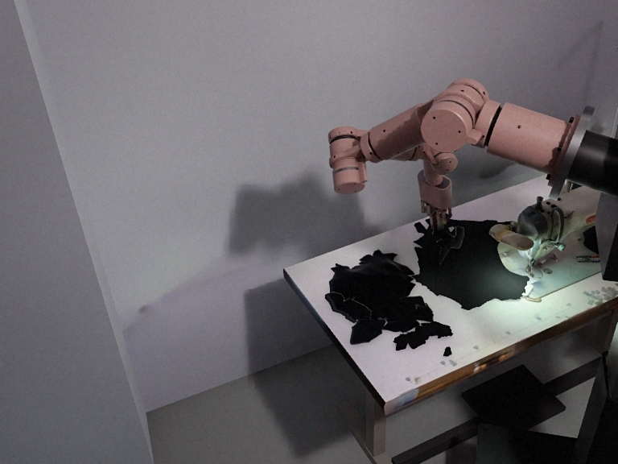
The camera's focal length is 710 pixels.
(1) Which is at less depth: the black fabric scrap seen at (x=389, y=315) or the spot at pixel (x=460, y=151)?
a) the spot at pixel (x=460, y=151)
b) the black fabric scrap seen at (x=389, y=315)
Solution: b
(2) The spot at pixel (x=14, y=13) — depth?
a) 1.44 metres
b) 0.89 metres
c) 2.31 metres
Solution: a
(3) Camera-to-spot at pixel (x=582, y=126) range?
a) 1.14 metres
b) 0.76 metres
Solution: a
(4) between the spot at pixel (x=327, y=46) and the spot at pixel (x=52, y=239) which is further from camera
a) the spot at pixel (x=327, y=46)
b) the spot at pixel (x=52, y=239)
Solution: a
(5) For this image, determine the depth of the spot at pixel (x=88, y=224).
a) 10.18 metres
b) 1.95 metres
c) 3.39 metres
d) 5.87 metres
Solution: b
